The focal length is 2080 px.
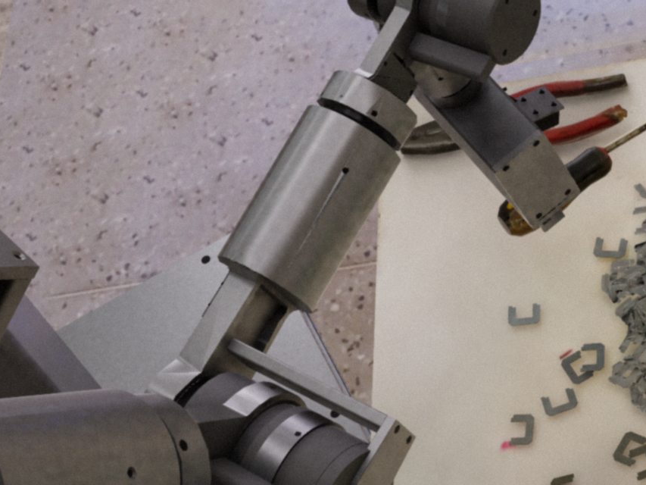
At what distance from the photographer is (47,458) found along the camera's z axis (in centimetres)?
104.5

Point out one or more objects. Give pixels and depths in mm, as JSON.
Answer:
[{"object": "loose grey clip", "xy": [597, 253], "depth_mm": 1644}, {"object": "red handled pliers", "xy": [565, 139], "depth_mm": 1696}]

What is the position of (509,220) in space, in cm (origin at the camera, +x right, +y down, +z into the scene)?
(14.3, -1.7, 159.2)

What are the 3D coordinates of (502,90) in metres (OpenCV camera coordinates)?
(0.125, -0.106, 1.451)

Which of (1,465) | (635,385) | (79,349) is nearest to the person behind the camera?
(1,465)

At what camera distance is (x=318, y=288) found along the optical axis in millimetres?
1291

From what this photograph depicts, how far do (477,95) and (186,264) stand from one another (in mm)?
710

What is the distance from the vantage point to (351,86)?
1.301m

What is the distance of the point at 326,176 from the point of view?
1284 millimetres

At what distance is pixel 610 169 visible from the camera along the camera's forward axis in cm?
160.6

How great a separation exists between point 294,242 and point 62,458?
273 mm

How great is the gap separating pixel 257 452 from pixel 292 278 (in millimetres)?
120

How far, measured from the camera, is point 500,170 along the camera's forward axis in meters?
1.421

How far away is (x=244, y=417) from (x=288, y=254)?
112 millimetres

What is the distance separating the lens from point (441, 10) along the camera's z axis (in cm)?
130.4

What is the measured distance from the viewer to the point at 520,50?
4.325 ft

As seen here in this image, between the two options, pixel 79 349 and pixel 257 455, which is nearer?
pixel 257 455

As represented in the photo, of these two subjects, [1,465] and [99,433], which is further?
[99,433]
